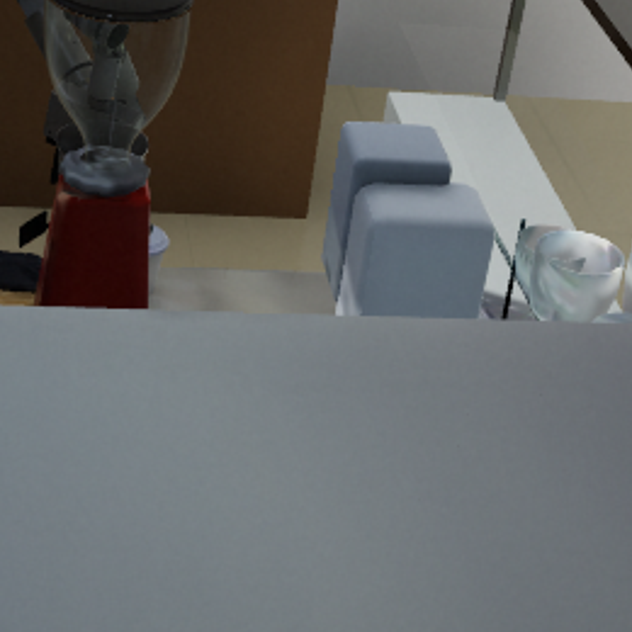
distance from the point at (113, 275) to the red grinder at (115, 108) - 0.26 m
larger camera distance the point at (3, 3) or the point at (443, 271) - the point at (3, 3)
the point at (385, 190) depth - 2.04 m
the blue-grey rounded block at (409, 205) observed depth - 2.01 m
